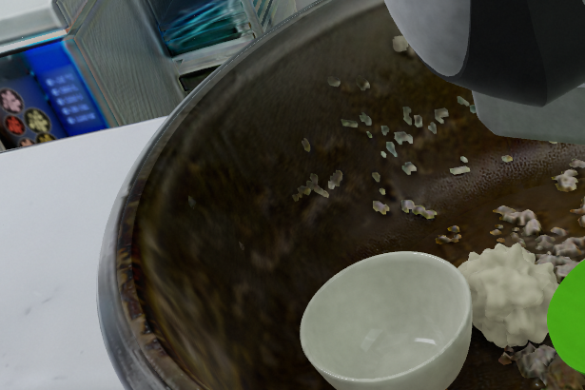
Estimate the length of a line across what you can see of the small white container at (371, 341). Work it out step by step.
True size ~ 10.9 cm
Opposite edges: (299, 331), (471, 331)
Size in pixels = 471 - 299 = 172 px
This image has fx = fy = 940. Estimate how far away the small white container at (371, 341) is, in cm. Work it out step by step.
Depth = focal length * true size / size in pixels = 940 * 10.9 / 172 = 59.6 cm
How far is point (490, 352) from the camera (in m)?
0.61
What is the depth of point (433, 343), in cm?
62.0
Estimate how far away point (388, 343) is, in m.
0.63
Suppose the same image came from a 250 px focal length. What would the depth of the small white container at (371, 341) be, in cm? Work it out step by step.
Depth = focal length * true size / size in pixels = 250 * 10.9 / 172 = 15.8 cm
